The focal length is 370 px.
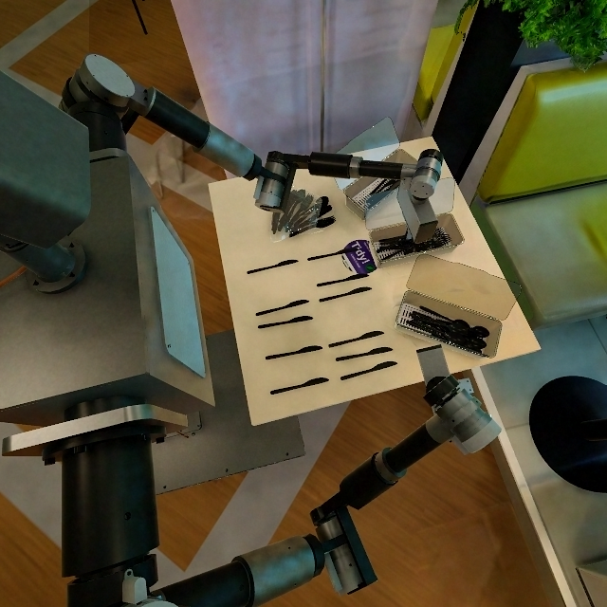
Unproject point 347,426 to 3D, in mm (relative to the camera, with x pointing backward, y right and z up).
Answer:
(-1646, 196, -545)

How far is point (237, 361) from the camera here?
4.533ft

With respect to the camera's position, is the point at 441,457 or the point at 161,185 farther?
the point at 161,185

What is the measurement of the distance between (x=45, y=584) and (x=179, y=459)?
847 millimetres

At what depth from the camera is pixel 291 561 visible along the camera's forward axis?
55.4cm

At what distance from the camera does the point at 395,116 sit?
1535mm

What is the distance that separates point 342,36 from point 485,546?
6.285ft

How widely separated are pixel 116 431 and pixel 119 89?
0.557 metres

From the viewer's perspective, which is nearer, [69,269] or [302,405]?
[69,269]

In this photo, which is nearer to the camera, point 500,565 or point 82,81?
point 82,81

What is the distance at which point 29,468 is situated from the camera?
5.319ft

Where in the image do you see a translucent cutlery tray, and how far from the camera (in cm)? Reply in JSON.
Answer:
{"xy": [443, 276], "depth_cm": 97.2}

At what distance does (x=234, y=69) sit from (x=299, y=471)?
1.528 metres

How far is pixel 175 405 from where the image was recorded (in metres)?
0.548

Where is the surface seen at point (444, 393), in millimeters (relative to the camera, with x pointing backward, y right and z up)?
(-484, 184, -117)

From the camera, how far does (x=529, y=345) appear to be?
100.8 cm

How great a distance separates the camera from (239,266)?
1128 mm

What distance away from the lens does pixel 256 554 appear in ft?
1.775
